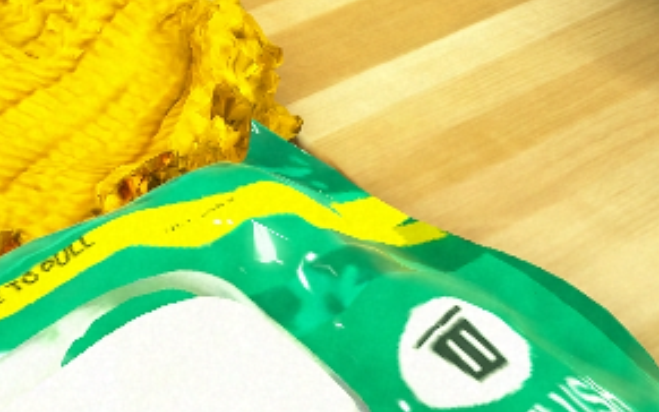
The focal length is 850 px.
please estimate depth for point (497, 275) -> ~22.8 cm
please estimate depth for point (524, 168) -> ~30.4 cm
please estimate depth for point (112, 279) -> ~20.4 cm
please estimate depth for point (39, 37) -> ~32.5 cm
